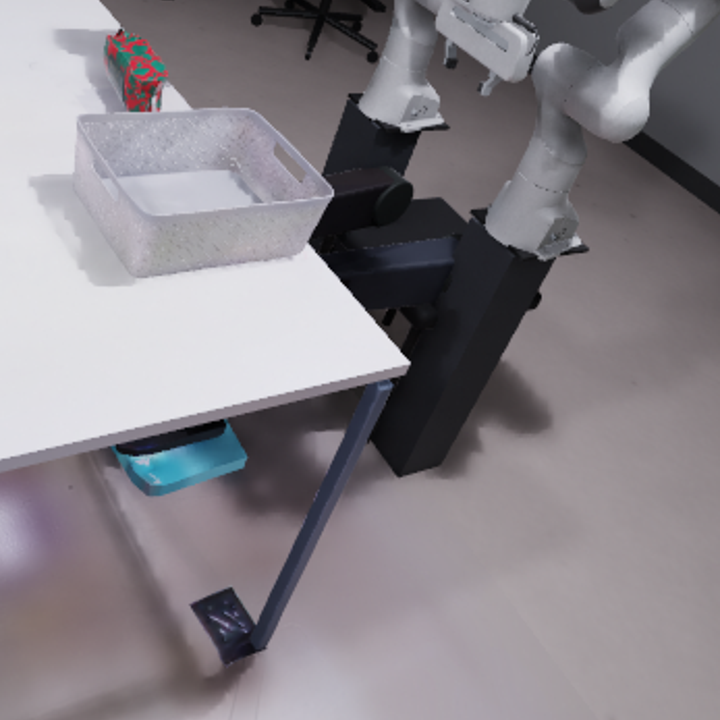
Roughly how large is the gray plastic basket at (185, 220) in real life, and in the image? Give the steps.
True size ≈ 40.2 cm
Edge pixels: (79, 197), (329, 186)
Size in the image = √((329 − 79)² + (197 − 186)²) = 250 px
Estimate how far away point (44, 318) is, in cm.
120.0
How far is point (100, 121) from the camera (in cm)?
143.1
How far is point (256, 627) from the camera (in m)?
1.715
